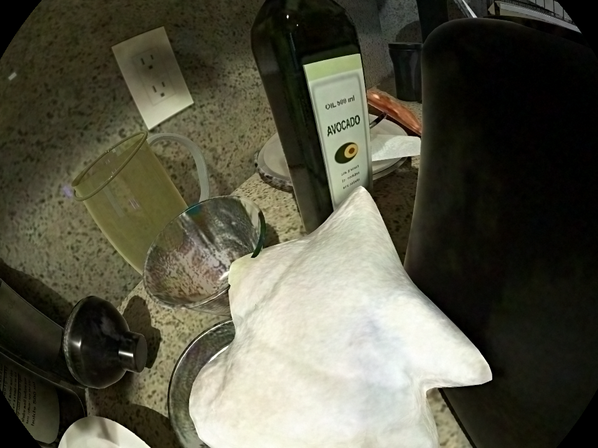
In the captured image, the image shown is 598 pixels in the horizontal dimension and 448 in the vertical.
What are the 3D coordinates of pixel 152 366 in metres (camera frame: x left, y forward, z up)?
(0.145, 0.171, -0.141)

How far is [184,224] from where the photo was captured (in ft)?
0.671

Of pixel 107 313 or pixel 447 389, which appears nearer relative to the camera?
pixel 447 389

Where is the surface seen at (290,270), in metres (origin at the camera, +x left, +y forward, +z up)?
(0.005, 0.125, -0.025)

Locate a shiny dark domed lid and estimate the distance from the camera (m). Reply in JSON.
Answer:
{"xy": [110, 339], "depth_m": 0.137}

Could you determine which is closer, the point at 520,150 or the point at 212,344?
the point at 520,150

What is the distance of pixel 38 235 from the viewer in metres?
0.137

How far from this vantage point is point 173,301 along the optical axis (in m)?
0.153

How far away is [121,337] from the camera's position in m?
0.150

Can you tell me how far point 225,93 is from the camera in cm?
28.3

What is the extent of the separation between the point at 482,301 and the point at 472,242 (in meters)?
0.024

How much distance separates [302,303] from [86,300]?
8.01 inches

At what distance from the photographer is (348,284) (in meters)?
0.104

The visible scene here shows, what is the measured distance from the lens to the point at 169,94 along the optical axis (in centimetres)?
22.2

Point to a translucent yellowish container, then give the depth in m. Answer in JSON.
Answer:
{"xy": [127, 200], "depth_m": 0.153}

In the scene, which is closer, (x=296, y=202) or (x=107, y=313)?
(x=107, y=313)

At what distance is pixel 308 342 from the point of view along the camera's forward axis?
89 mm

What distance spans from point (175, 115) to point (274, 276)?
241mm

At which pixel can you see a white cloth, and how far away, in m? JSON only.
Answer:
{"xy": [338, 384], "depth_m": 0.073}

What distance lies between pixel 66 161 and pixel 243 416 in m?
0.270
